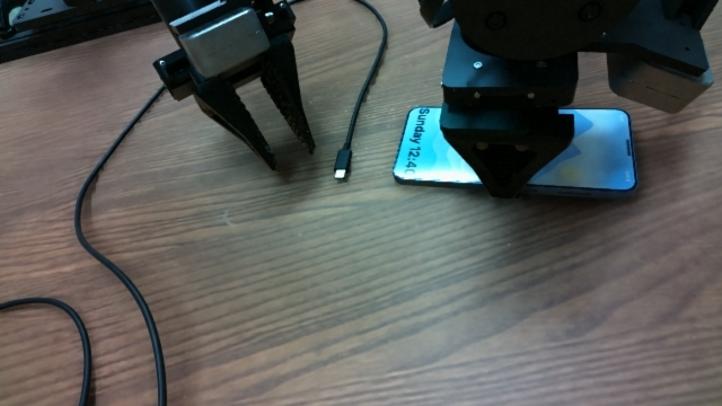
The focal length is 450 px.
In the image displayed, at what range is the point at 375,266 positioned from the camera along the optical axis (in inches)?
11.47

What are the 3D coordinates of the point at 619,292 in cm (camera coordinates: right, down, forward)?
(14.4, 5.0, 24.9)

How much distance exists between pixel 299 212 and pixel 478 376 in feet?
0.547

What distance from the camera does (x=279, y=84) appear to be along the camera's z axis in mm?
318

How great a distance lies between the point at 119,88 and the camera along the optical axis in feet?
1.631

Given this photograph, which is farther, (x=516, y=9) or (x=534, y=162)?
(x=534, y=162)

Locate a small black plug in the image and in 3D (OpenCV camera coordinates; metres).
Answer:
(343, 168), at (-0.013, -0.026, 0.341)

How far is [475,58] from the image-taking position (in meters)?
0.239

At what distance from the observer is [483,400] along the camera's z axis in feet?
0.754

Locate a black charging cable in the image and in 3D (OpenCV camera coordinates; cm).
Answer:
(148, 316), at (-12.3, 6.6, 26.0)

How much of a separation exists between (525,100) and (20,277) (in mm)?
384

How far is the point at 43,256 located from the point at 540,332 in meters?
0.371

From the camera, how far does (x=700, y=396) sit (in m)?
0.212

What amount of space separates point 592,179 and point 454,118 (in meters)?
0.111

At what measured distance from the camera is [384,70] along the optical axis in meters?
0.419

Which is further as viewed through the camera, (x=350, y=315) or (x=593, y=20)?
(x=350, y=315)

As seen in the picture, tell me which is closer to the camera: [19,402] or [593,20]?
[593,20]

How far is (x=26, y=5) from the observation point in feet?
1.915

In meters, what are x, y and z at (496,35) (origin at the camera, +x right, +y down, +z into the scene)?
(0.044, -0.055, 0.147)
